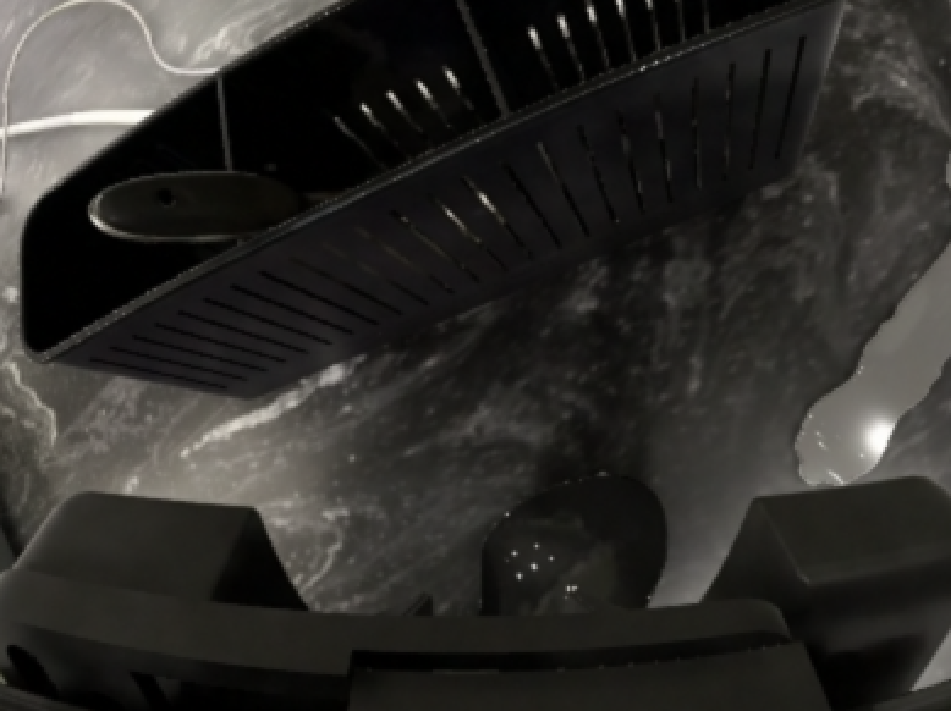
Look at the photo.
fingers to the black utensil holder located at x=746, y=106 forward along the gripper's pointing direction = 6.6 cm
fingers to the dark utensil located at x=201, y=218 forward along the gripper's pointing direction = 3.2 cm
fingers to the spot at pixel x=165, y=247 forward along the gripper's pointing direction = 12.5 cm
fingers to the spot at pixel x=891, y=218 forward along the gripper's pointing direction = 9.8 cm
